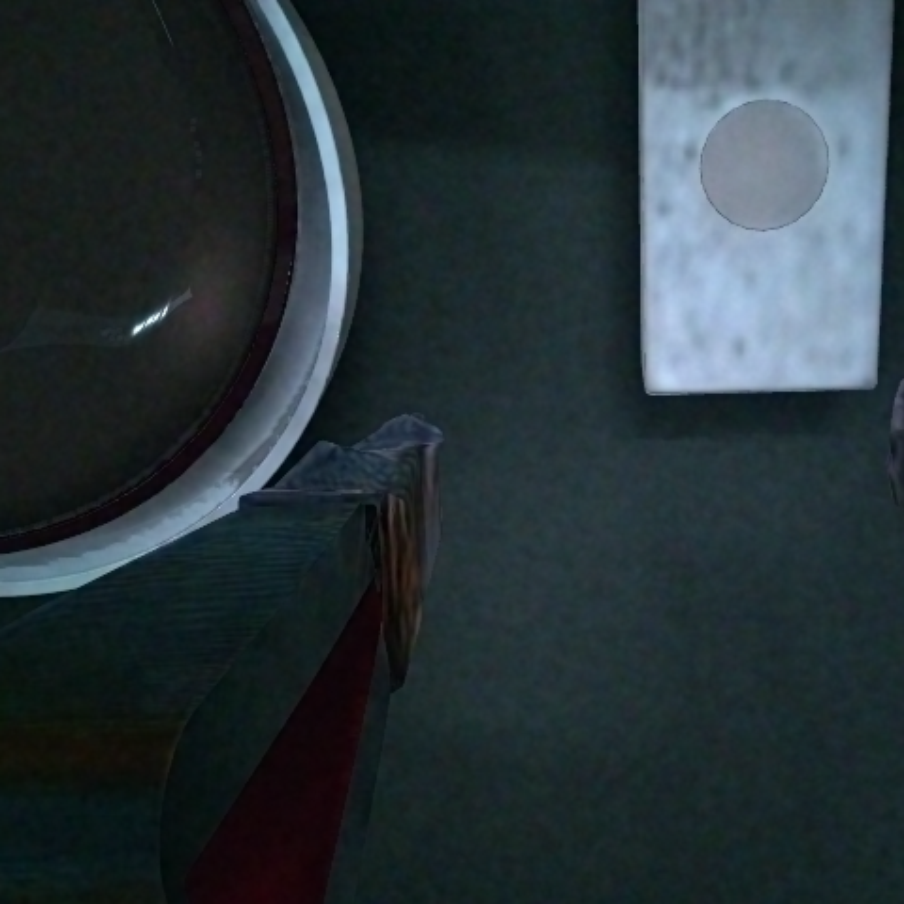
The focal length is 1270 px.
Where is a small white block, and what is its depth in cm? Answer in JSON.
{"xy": [720, 144], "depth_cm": 18.9}
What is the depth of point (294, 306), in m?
0.211
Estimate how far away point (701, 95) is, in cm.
18.8
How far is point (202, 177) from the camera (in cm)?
17.3
